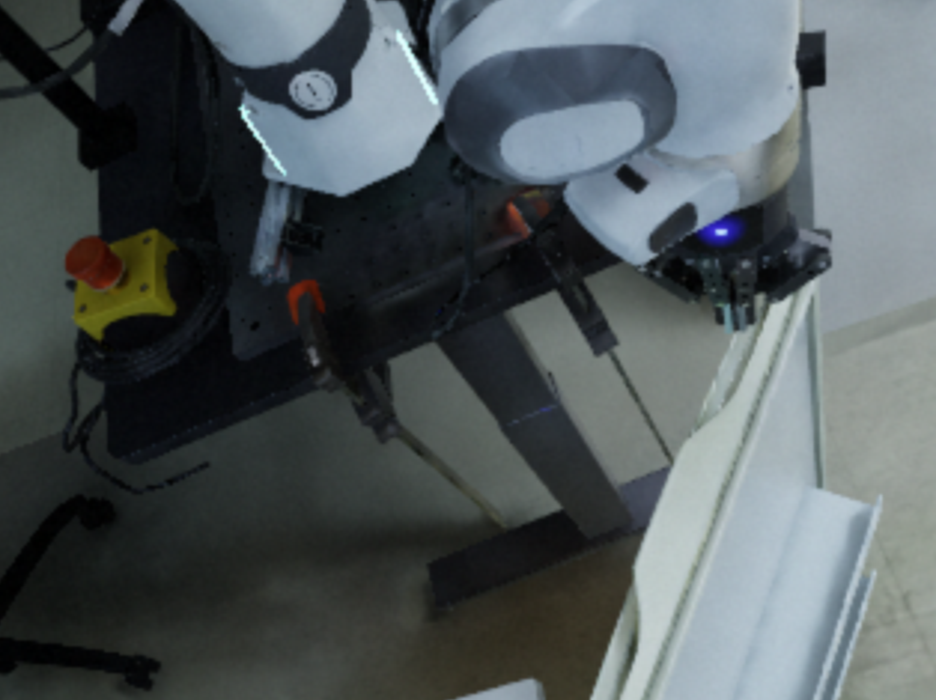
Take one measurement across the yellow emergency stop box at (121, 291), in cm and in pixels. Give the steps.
True span ≈ 10.6 cm
Edge pixels: (75, 296), (199, 284)
Span in pixels = √((199 - 75)² + (296 - 284)²) = 125 px
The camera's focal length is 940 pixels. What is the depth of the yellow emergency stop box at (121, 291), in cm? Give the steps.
Distance from the camera = focal length · true span / span in pixels = 940 · 10.6 / 125 = 79.7 cm
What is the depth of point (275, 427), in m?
1.877
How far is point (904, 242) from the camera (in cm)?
139.9
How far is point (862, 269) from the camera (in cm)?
143.9
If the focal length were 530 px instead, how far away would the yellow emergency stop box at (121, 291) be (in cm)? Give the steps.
Distance from the camera = focal length · true span / span in pixels = 530 · 10.6 / 125 = 44.9 cm
